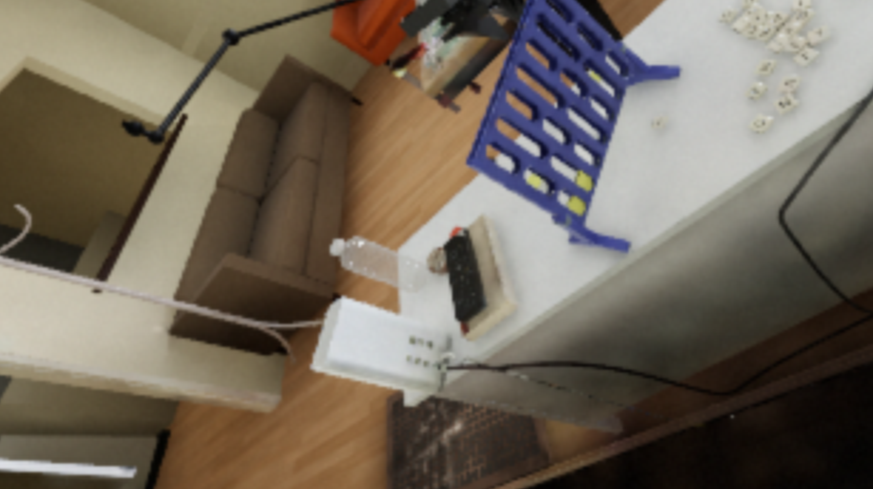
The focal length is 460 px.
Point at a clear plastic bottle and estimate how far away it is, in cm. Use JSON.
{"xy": [382, 260], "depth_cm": 86.0}
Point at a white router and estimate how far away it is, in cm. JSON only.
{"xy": [362, 336], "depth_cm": 68.0}
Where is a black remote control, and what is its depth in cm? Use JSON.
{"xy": [470, 288], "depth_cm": 72.9}
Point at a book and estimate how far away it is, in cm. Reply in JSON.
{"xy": [490, 277], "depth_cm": 74.2}
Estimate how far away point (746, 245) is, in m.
0.643
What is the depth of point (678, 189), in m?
0.586
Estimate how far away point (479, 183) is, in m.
0.928
